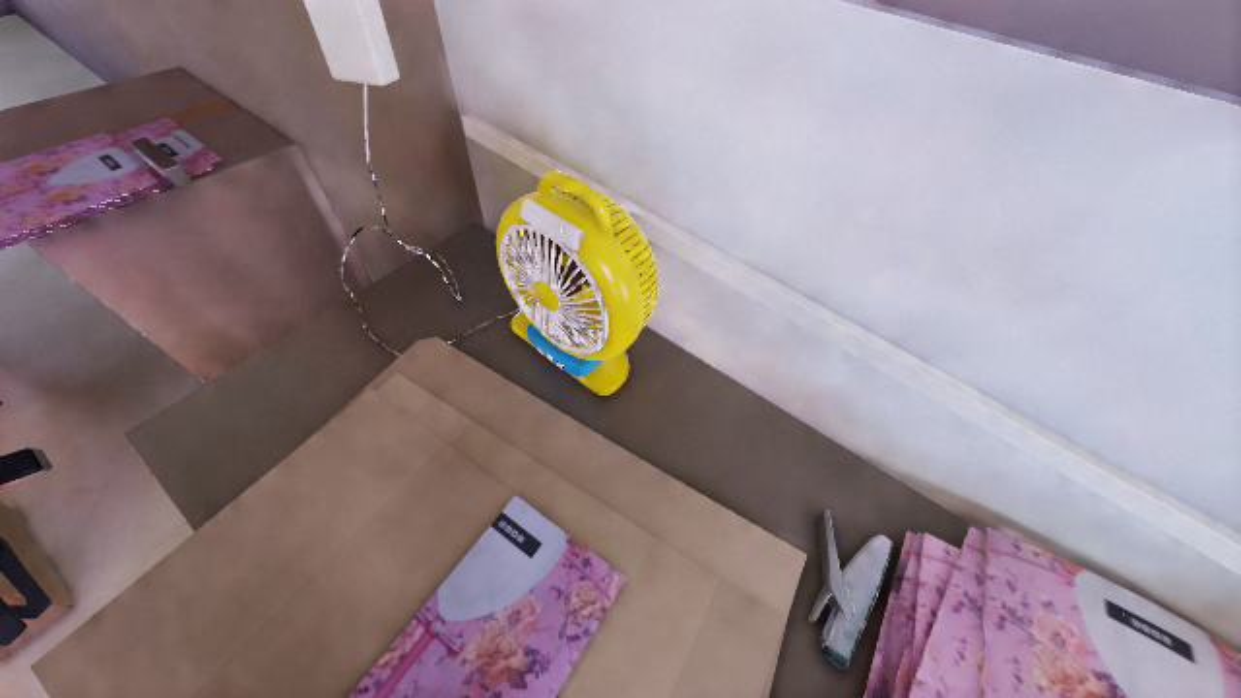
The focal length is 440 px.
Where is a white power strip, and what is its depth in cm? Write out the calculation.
Pixel: (338, 31)
Opposite edges: (322, 49), (385, 31)
Size in pixels = sqrt((385 - 322)^2 + (49 - 31)^2) = 66 px
True size ≈ 7.6 cm
Distance = focal length * true size / size in pixels = 440 * 7.6 / 66 = 50.7 cm
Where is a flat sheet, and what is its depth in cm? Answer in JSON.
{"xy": [712, 656], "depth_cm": 45.4}
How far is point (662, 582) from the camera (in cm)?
49.3
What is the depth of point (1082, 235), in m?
0.332
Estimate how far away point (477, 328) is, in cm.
72.4
